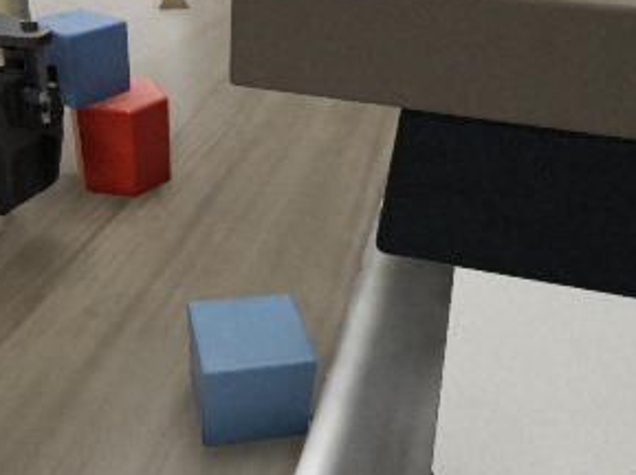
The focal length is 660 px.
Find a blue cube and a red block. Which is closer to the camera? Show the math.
Blue cube: pixel (251, 355), depth ≈ 16.9 cm
Red block: pixel (130, 128), depth ≈ 26.8 cm
Depths: 16.9 < 26.8
Closer to the camera: blue cube
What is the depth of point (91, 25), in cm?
25.6
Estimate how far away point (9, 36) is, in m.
0.198
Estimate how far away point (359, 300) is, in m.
0.226
